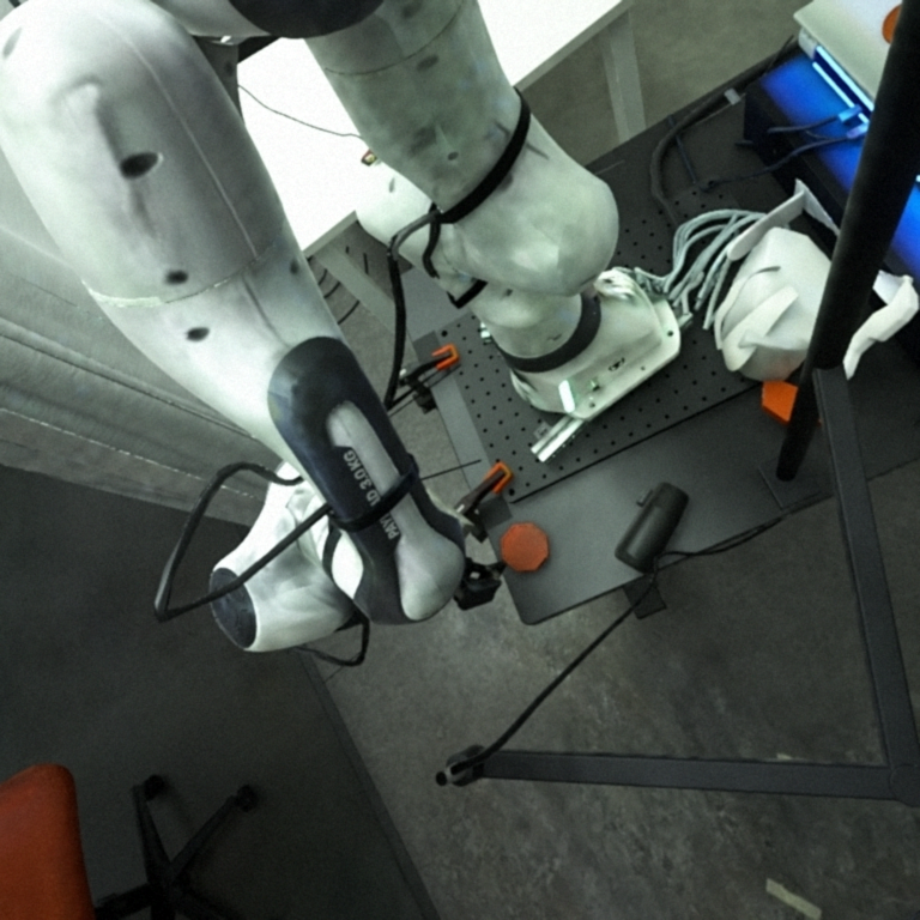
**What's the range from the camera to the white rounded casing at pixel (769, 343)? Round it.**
It's roughly 29 inches from the lens.

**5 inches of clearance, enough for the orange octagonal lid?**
Yes

